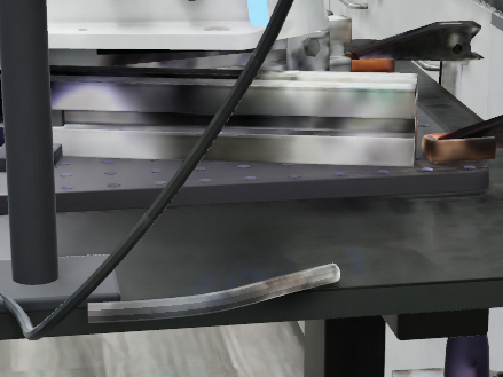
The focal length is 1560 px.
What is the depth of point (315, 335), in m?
1.054
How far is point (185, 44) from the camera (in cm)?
89.2
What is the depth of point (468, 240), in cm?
80.6
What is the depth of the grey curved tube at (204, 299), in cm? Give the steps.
True size: about 12.3 cm
Edge pixels: (88, 318), (340, 277)
Size in the image = sqrt((340 - 88)^2 + (318 - 277)^2) = 255 px
Distance = focal length * true size / size in the image = 1560 * 12.3 / 255 = 75.2 cm
